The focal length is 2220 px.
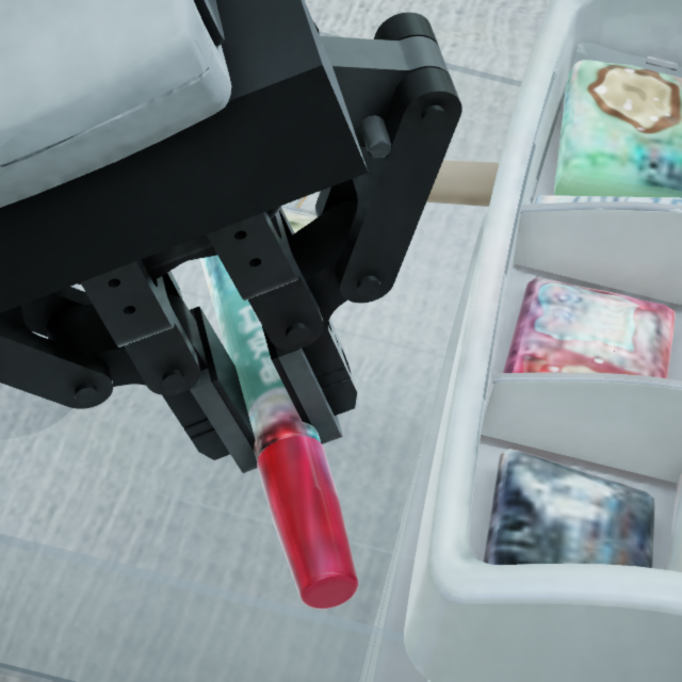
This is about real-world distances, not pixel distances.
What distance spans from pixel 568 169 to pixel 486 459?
9.3cm

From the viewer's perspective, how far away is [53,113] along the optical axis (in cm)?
31.2

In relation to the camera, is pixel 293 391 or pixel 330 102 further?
pixel 293 391

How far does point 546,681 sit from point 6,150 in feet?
0.65

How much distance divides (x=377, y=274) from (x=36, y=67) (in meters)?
0.16

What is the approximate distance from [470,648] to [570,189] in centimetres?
14.9

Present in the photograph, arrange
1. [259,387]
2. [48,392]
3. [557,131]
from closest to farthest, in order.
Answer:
1. [48,392]
2. [259,387]
3. [557,131]

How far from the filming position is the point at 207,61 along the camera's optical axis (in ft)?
1.03

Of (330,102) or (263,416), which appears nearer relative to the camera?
(330,102)

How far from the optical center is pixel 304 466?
49.0 centimetres

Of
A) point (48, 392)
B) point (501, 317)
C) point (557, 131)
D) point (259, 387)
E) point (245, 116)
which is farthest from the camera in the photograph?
point (557, 131)

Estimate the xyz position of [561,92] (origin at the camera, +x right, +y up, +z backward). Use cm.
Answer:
(5.9, 6.7, -59.6)

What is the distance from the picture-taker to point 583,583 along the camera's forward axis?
443 millimetres

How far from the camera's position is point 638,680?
0.46m

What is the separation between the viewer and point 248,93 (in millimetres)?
331

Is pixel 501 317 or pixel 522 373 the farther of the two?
pixel 501 317

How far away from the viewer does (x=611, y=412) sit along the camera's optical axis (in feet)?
1.63

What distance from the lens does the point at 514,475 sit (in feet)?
1.61

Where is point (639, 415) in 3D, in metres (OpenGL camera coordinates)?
(0.067, -0.016, -0.495)

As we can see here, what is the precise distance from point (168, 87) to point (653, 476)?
0.23 m

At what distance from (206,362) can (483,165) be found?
0.531 ft

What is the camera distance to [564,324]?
20.72 inches

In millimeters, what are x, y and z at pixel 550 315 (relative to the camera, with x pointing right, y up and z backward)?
(50, 6, -528)
